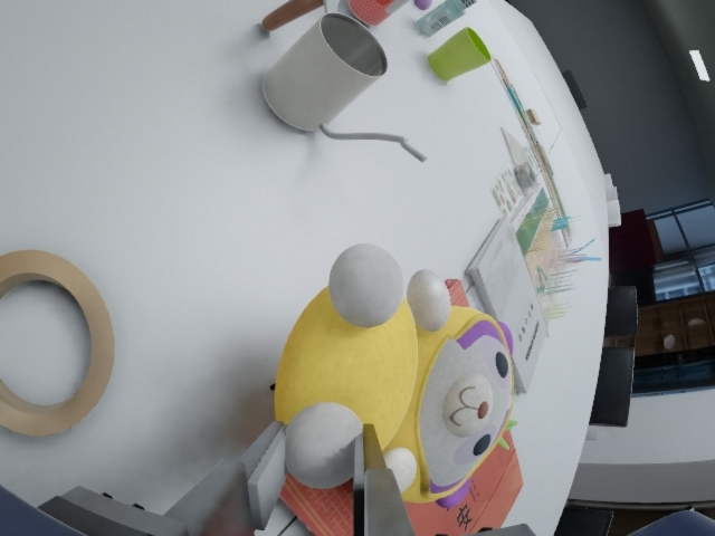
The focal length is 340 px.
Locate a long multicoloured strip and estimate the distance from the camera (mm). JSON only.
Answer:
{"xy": [546, 162], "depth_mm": 820}

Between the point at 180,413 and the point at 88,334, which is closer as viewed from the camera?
the point at 88,334

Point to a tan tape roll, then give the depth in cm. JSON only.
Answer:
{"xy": [69, 276], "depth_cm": 13.7}

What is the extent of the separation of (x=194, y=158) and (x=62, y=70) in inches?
5.40

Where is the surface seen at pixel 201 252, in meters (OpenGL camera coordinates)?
(-0.106, 0.010, -0.215)

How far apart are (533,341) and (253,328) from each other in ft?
1.545

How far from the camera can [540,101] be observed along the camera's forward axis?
109.4 centimetres

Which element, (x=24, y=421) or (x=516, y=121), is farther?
(x=516, y=121)

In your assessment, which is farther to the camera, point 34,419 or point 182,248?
point 182,248

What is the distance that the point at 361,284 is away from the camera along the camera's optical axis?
0.427 feet

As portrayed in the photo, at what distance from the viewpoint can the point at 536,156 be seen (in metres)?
0.795

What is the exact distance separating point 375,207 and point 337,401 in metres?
0.234

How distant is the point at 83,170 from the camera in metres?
0.165

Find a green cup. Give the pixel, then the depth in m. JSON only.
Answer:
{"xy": [467, 41], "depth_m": 0.429}

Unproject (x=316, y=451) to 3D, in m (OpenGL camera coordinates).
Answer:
(-0.014, -0.062, -0.103)

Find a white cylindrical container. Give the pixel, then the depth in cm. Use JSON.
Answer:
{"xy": [303, 94], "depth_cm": 24.9}

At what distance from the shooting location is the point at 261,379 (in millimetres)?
226

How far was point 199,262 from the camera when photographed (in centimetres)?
21.3

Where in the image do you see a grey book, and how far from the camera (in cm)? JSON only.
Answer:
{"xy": [511, 277], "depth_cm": 48.0}

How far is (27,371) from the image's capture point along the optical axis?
0.124 metres

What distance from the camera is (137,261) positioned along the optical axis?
0.185 meters

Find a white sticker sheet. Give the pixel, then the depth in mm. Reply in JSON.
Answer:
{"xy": [517, 192], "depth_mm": 617}

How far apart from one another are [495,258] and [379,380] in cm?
36.4
